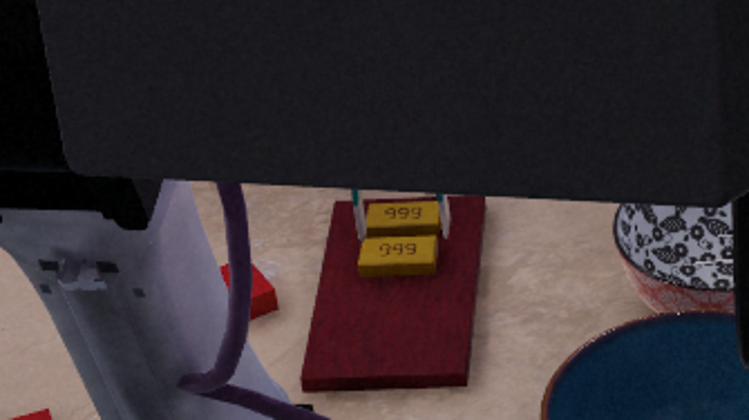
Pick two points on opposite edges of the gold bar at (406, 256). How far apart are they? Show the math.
Actual size ~ 4.0 cm
Edge pixels: (359, 256), (435, 256)
Size in the image = 435 - 359 = 76 px
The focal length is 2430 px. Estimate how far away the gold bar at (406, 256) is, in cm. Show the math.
Distance = focal length * actual size / size in the image = 2430 * 4.0 / 76 = 127.9 cm
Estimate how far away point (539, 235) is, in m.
1.33
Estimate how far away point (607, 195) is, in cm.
41.0
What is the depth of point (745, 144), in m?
0.39
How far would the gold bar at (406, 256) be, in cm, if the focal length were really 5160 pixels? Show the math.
Distance = focal length * actual size / size in the image = 5160 * 4.0 / 76 = 271.6 cm
